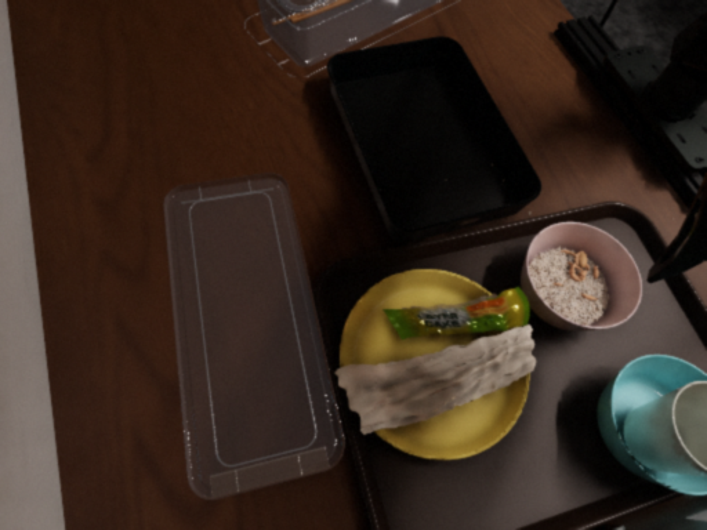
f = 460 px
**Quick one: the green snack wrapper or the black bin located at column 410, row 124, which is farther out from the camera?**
The black bin

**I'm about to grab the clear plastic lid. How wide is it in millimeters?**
142 millimeters

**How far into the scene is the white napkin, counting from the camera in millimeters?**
421 millimeters

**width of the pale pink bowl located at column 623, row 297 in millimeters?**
120 millimeters

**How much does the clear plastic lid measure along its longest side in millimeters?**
332 millimeters

